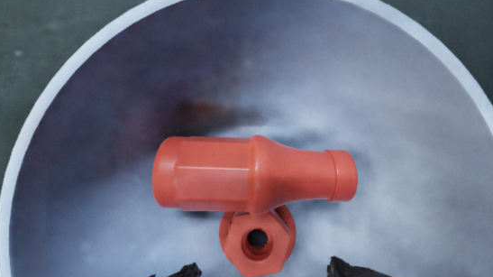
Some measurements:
1. Please report the distance between the fingertips and the red toy nut at (274, 262).
about 0.015 meters
2. Please report the distance between the fingertips and the point at (334, 218).
about 0.042 meters
